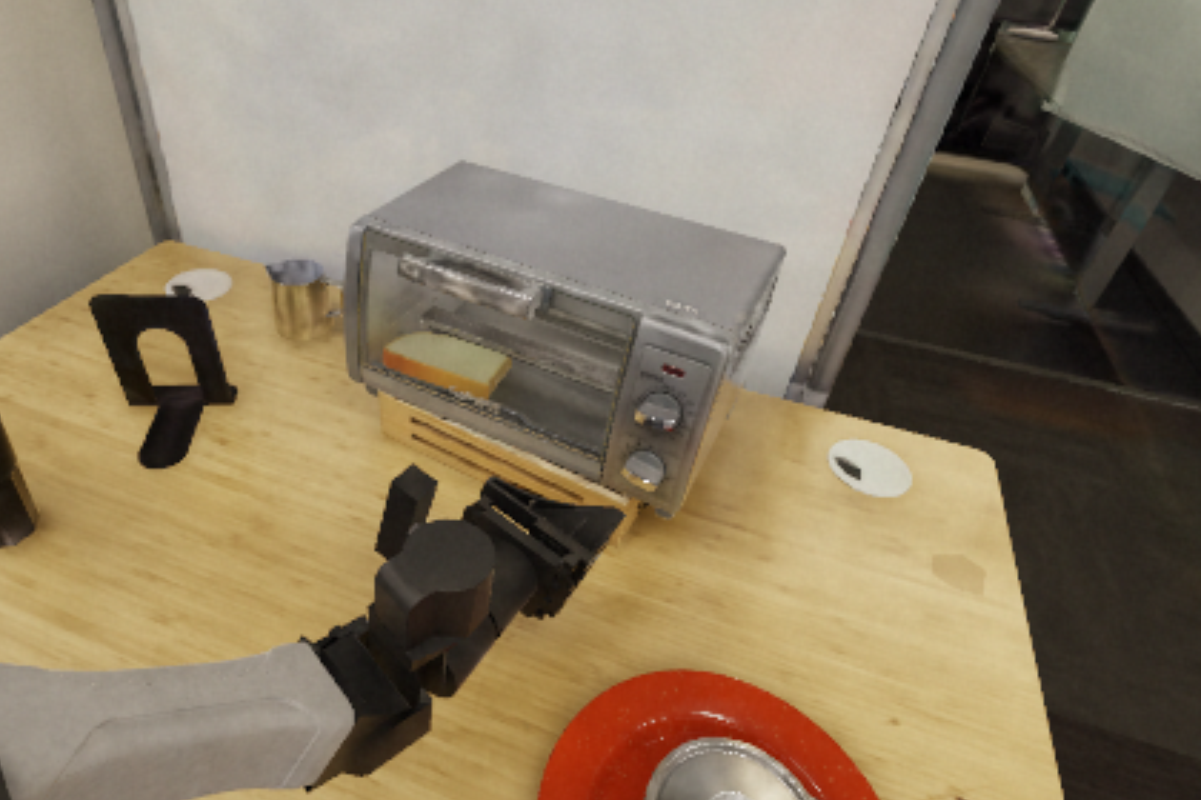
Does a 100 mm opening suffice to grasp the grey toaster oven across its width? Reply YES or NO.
NO
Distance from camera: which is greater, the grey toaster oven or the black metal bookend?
The black metal bookend
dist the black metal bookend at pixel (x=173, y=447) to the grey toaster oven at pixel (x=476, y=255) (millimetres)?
409 mm
